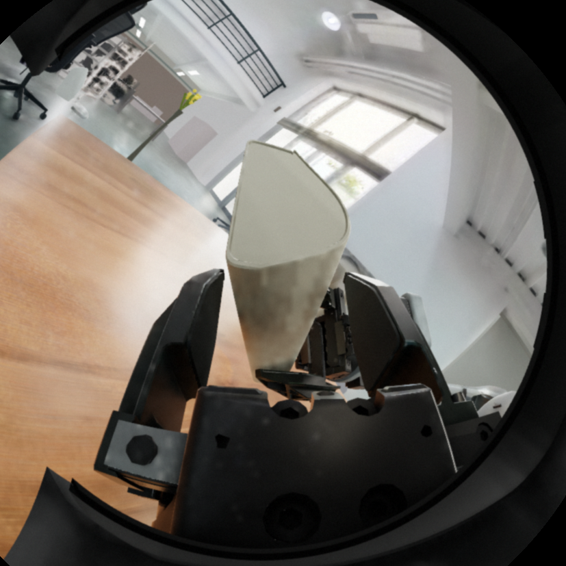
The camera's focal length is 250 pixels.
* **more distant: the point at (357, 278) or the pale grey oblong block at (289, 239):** point at (357, 278)
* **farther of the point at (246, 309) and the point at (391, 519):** point at (246, 309)
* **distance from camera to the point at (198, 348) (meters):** 0.067
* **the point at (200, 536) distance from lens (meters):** 0.014
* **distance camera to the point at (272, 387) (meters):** 0.156
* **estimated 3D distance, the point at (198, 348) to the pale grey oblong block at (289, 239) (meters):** 0.040
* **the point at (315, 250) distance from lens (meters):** 0.063
